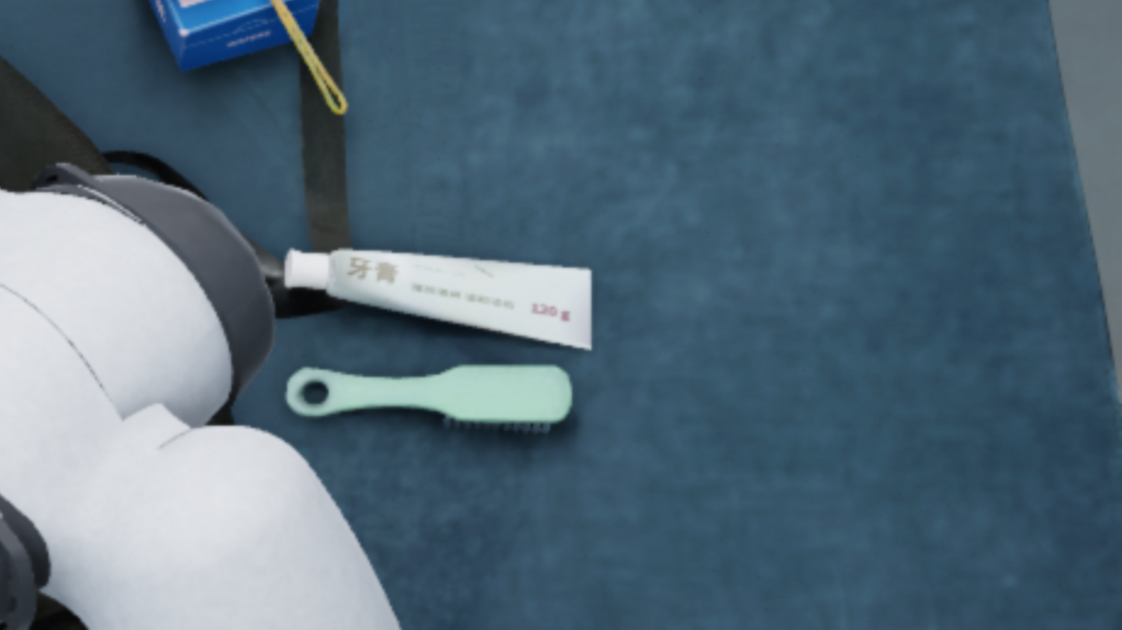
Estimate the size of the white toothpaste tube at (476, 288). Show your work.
Real size ~ 16.3 cm
Edges: (328, 261), (590, 310)
Apparent size = sqrt((590 - 328)**2 + (310 - 261)**2) = 267 px
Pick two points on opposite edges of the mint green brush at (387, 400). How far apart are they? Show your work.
Real size ~ 16.6 cm
Edges: (287, 400), (571, 400)
Apparent size = 571 - 287 = 284 px
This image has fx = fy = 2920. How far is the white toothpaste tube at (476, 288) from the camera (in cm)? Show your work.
Distance from the camera = focal length * real size / apparent size = 2920 * 16.3 / 267 = 178.3 cm
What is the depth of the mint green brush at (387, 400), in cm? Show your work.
Distance from the camera = focal length * real size / apparent size = 2920 * 16.6 / 284 = 170.7 cm
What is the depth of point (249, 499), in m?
1.07
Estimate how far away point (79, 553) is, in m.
1.09
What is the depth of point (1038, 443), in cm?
174.5
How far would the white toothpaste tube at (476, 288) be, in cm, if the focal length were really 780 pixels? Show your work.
Distance from the camera = focal length * real size / apparent size = 780 * 16.3 / 267 = 47.6 cm
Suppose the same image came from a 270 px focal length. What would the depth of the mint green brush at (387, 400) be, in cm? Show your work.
Distance from the camera = focal length * real size / apparent size = 270 * 16.6 / 284 = 15.8 cm
